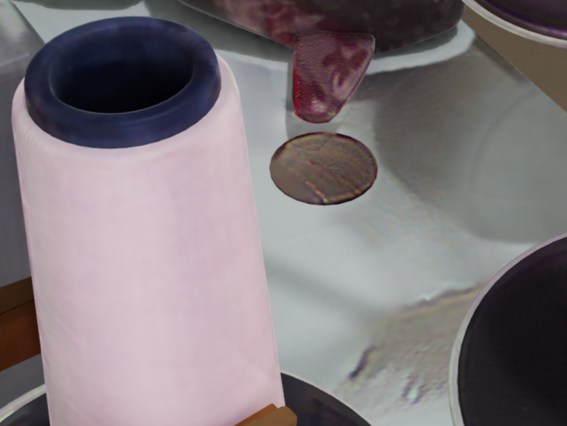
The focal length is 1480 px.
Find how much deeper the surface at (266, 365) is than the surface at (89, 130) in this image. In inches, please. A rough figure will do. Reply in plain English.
The distance from the camera to the surface at (266, 365) exceeds that to the surface at (89, 130) by 2 inches.
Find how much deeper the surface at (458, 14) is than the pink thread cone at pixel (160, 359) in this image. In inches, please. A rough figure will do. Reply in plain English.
The distance from the camera to the surface at (458, 14) exceeds that to the pink thread cone at pixel (160, 359) by 17 inches.
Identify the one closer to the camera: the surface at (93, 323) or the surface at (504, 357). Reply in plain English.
Of the surface at (93, 323) and the surface at (504, 357), the shallower in depth is the surface at (93, 323).
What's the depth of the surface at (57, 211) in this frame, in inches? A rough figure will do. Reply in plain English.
The surface at (57, 211) sits 10 inches from the camera.
